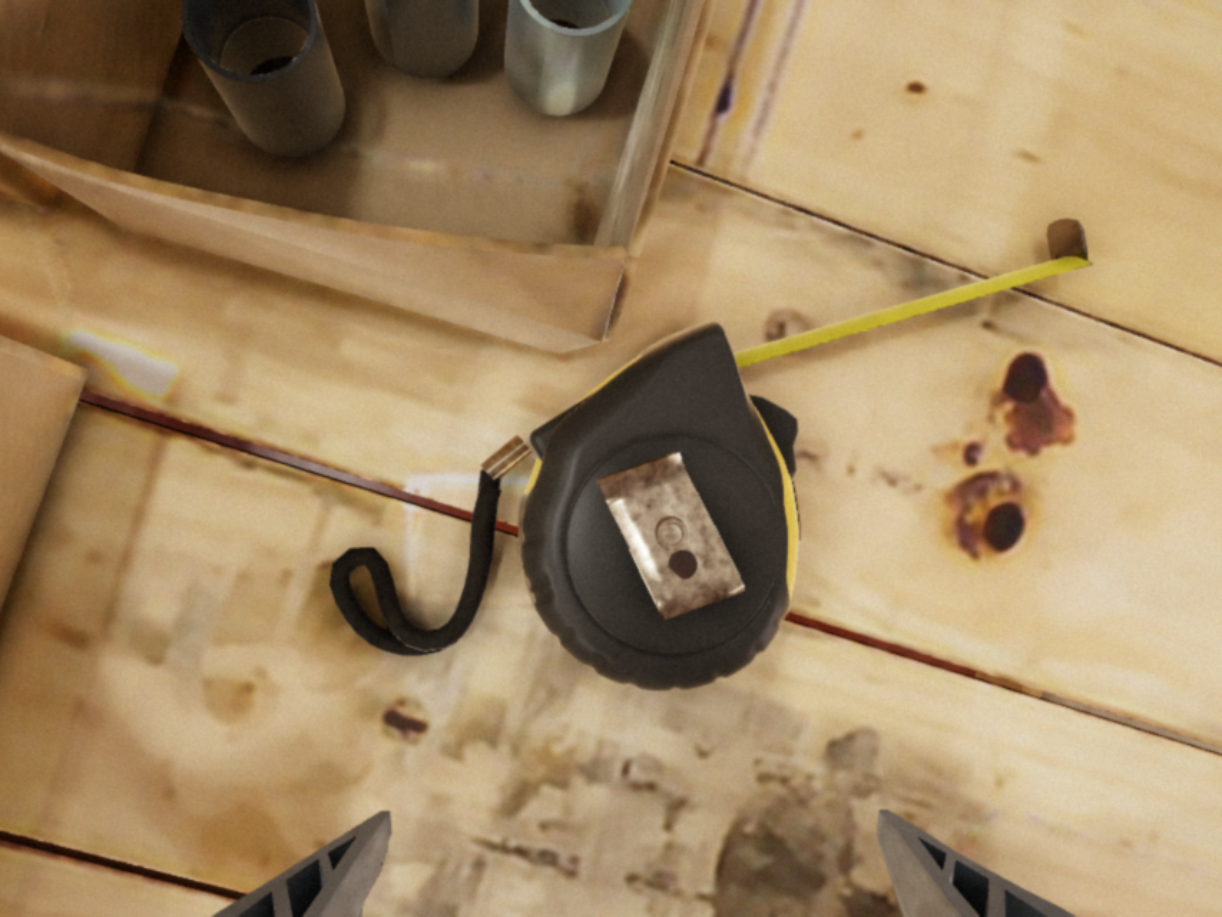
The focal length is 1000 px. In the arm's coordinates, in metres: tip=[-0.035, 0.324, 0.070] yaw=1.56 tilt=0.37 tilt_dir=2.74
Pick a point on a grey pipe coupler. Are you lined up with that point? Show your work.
Grey pipe coupler: pixel (229, 32)
Going straight down, the gripper lands at: (567, 687)
Offset right in the image ≈ -0.083 m
Offset up in the image ≈ 0.161 m
Image right, in the arm's axes = (cos(yaw), sin(yaw)) = (cos(1.56), sin(1.56)) = (0.011, 1.000)
Image up, in the arm's axes = (-sin(yaw), cos(yaw)) = (-1.000, 0.011)
Move = offset right * image right + offset up * image up = -0.083 * (0.011, 1.000) + 0.161 * (-1.000, 0.011) = (-0.162, -0.081) m
Goal = tip + move = (-0.035, 0.324) + (-0.162, -0.081) = (-0.197, 0.243) m
Length of the move = sqrt((-0.162)^2 + (-0.081)^2) = 0.181 m
Lined up (within 0.02 m)? 0.181 >= 0.02, so no
